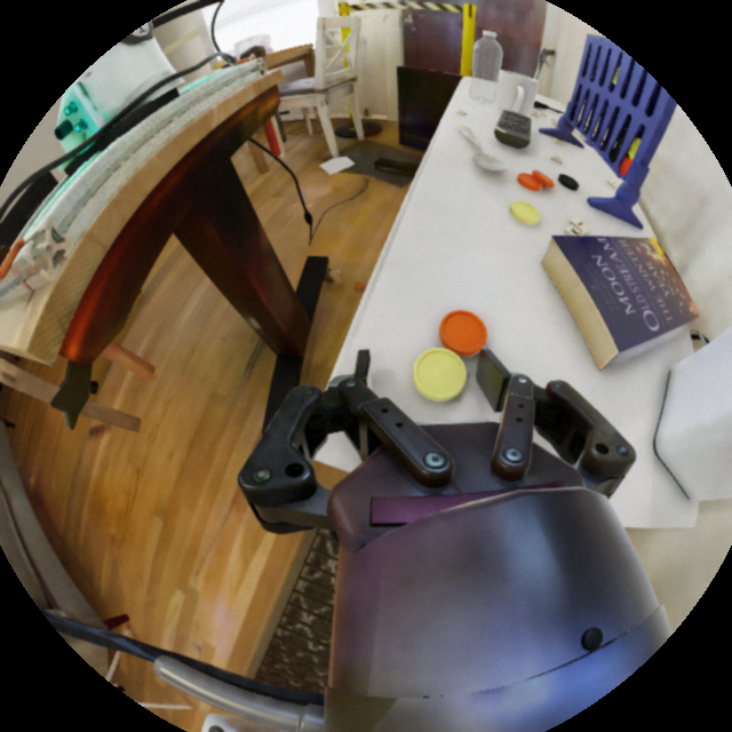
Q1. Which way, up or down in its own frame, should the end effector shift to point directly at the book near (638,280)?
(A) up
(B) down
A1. A

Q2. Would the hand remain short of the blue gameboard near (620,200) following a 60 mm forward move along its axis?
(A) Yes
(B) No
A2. A

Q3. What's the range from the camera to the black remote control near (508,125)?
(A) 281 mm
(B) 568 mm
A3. A

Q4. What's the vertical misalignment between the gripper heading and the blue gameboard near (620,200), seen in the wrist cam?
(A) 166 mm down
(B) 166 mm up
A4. B

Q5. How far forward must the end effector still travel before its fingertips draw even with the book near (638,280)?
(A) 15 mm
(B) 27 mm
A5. B

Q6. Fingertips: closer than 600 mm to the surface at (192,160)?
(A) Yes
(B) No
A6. A

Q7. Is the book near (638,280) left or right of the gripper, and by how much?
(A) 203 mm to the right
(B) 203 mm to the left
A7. A

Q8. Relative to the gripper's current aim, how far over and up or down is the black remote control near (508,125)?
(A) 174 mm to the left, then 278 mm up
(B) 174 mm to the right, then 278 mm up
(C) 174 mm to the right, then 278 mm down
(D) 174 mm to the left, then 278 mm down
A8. B

